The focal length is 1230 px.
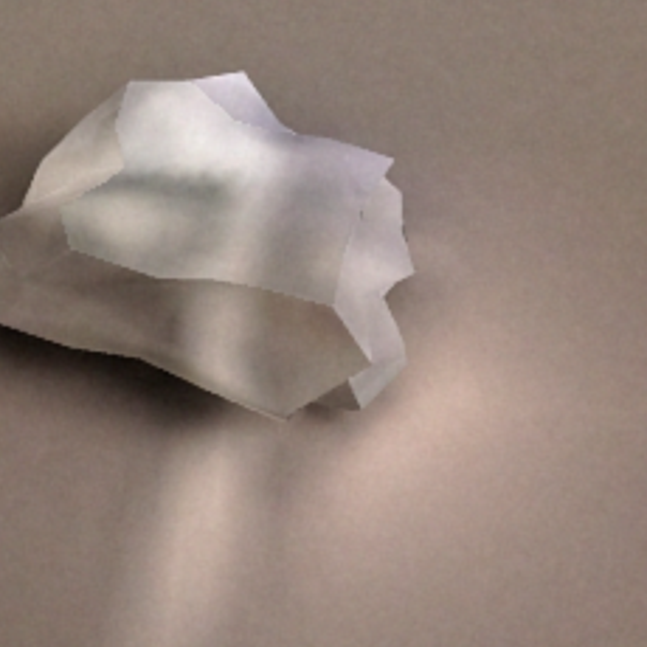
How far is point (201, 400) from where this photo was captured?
0.14 meters

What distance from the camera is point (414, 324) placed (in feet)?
0.50

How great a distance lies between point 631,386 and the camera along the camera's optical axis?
0.15 metres

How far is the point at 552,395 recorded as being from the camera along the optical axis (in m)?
0.14

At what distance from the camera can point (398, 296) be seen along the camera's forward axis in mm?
155

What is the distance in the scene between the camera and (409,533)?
0.428 ft

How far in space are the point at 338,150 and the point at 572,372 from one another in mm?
39

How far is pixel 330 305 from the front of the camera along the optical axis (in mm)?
134

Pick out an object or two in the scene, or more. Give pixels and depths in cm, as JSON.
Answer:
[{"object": "white scrap", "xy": [223, 203], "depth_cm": 14.4}]

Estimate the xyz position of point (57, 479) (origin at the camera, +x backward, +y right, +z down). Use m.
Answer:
(-0.133, -0.028, 0.016)

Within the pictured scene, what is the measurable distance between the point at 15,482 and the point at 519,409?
0.06 m

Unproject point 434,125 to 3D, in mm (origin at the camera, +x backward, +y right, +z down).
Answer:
(-181, 16, -29)

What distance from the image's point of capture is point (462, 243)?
0.534ft
